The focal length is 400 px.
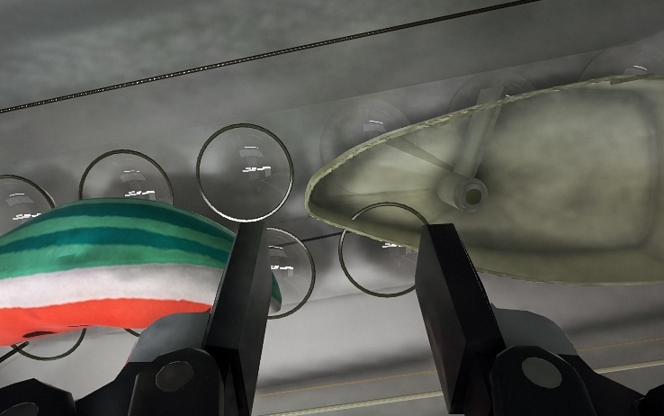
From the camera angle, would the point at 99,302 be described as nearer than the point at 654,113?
Yes

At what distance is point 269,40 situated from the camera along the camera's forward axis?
0.168 metres

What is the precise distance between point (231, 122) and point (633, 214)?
0.566ft

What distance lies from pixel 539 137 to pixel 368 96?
2.83 inches

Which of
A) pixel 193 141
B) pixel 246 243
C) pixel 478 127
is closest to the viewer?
pixel 246 243

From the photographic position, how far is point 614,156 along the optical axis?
6.26 inches

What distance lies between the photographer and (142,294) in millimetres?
122

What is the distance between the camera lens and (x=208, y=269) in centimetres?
12.9

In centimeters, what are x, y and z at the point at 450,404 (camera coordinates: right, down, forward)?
(2.2, 3.6, 7.3)

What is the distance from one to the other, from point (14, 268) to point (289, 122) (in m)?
0.113

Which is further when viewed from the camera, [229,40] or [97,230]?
[229,40]

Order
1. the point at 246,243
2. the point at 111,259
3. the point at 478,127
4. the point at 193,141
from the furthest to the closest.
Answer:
the point at 193,141, the point at 478,127, the point at 111,259, the point at 246,243

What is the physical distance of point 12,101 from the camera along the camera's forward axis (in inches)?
6.90

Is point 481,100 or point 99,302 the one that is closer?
point 99,302

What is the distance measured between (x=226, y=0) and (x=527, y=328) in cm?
14.3

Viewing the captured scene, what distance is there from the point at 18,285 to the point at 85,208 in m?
0.031

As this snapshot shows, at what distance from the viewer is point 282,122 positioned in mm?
178

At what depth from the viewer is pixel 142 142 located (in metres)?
0.180

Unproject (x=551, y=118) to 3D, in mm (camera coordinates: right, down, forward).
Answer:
(87, -36, 158)

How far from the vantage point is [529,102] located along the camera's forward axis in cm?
15.8

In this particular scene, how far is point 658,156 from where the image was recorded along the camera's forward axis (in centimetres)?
15.7

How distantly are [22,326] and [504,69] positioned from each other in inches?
8.21

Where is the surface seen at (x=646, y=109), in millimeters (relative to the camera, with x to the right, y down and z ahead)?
(122, -38, 155)
